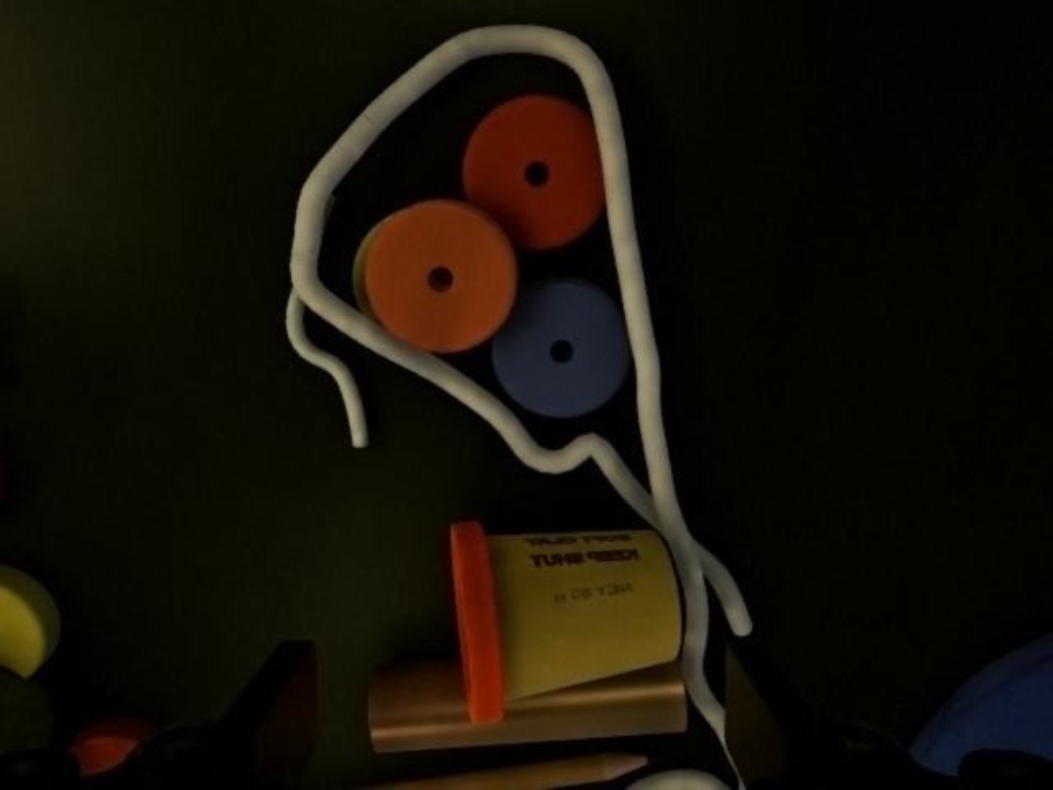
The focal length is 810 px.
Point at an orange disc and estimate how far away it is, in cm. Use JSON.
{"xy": [466, 298], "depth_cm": 19.6}
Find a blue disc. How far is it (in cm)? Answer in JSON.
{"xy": [538, 311], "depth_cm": 20.8}
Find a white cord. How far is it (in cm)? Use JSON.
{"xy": [691, 568], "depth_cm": 22.0}
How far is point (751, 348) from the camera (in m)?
0.222
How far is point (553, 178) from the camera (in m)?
0.198
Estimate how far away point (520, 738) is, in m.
0.229
